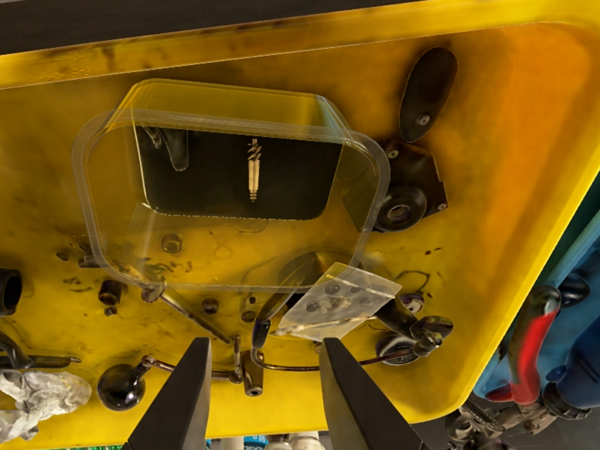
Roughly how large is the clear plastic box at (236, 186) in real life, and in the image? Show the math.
Physical size ≈ 10.8 cm
Opposite edges: (75, 181), (386, 191)
Size in the image = sqrt((386 - 75)^2 + (191 - 181)^2) = 311 px
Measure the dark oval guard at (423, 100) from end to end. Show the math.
Physical size ≈ 3.7 cm
Opposite edges: (408, 142), (443, 47)
Size in the image = sqrt((443 - 408)^2 + (142 - 47)^2) = 101 px
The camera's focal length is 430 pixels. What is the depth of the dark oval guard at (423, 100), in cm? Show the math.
Depth = focal length * physical size / size in the image = 430 * 3.7 / 101 = 15.8 cm
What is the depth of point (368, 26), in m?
0.114
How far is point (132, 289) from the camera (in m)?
0.258
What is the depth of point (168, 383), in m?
0.094
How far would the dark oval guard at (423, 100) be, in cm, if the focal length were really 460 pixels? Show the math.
Depth = focal length * physical size / size in the image = 460 * 3.7 / 101 = 16.9 cm
